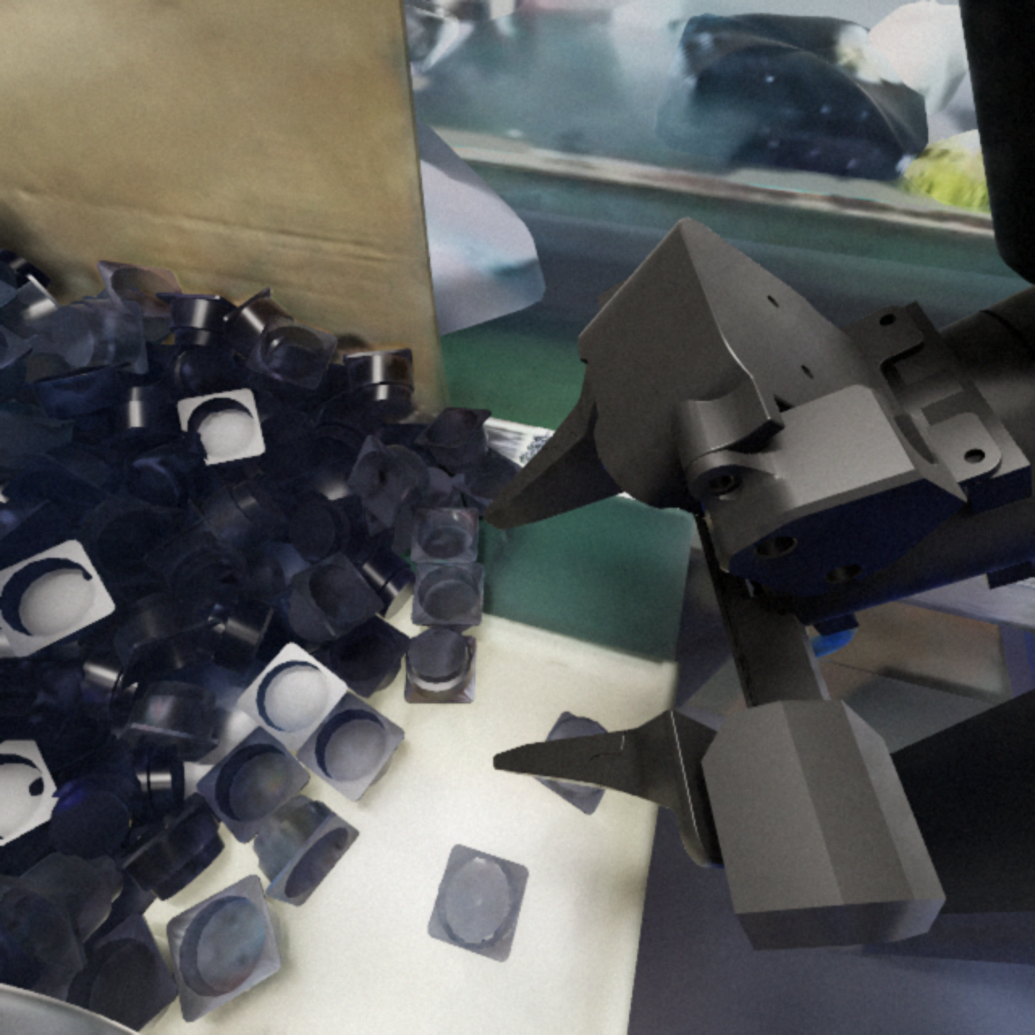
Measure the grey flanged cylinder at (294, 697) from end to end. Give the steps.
Actual size ~ 4.4 cm
Endpoints: (262, 671), (323, 721)
Size in pixels = sqrt((323 - 262)**2 + (721 - 671)**2) = 79 px
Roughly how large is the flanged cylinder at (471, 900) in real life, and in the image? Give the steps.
Actual size ~ 4.1 cm
Endpoints: (438, 889), (518, 916)
Size in pixels = sqrt((518 - 438)**2 + (916 - 889)**2) = 84 px
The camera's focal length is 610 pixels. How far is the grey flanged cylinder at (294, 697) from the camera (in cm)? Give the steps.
Distance = focal length * actual size / size in pixels = 610 * 4.4 / 79 = 34.0 cm
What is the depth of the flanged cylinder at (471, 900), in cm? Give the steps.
Distance = focal length * actual size / size in pixels = 610 * 4.1 / 84 = 29.8 cm
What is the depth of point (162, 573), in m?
0.34
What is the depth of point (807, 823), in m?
0.11
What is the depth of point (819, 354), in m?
0.12
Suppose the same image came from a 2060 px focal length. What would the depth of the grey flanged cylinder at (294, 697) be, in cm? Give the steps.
Distance = focal length * actual size / size in pixels = 2060 * 4.4 / 79 = 114.7 cm
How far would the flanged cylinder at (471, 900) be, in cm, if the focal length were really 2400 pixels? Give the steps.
Distance = focal length * actual size / size in pixels = 2400 * 4.1 / 84 = 117.1 cm
